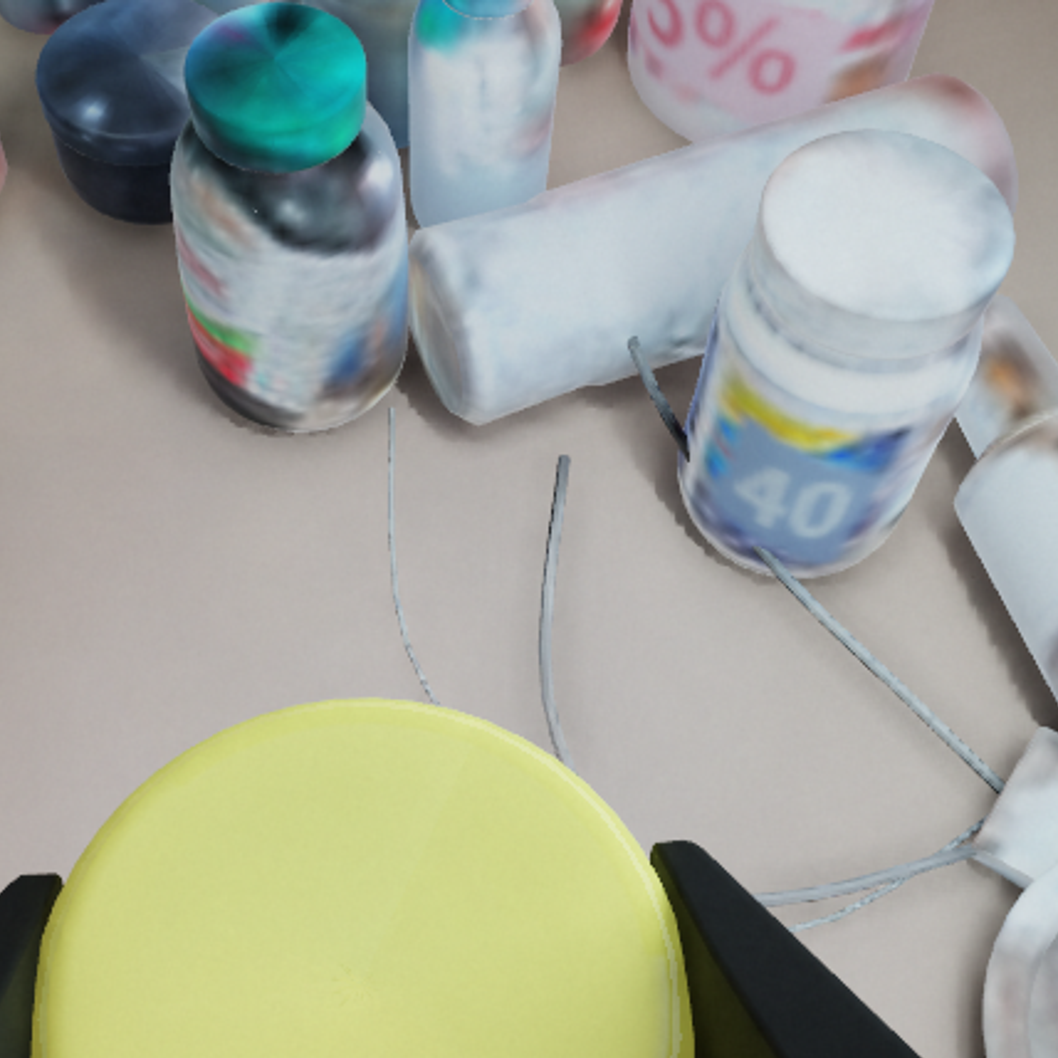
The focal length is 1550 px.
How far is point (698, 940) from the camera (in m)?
0.092
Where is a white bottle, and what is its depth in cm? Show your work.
Location: (824, 458)
Edge pixels: (697, 388), (926, 463)
Apparent span = √((926 − 697)² + (463 − 388)²) = 241 px
Physical span ≈ 5.7 cm
Depth = focal length × physical span / apparent span = 1550 × 5.7 / 241 = 36.7 cm
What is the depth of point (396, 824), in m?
0.100
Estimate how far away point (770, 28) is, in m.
0.446
